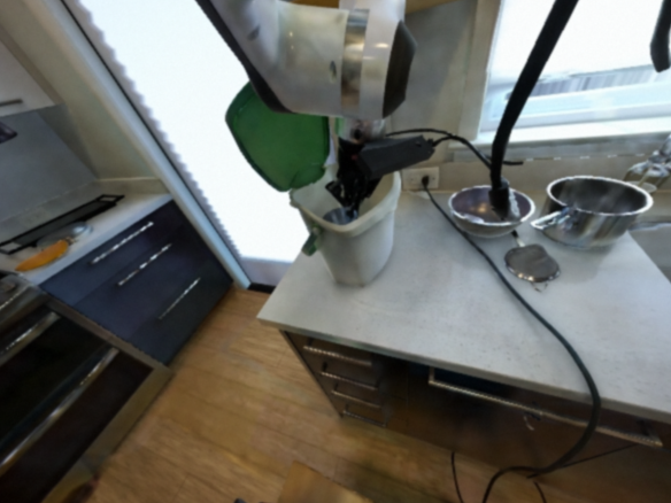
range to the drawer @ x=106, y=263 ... 120.2 cm
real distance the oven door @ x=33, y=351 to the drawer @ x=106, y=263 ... 41.0 cm
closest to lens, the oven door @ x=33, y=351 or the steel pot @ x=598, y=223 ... the steel pot
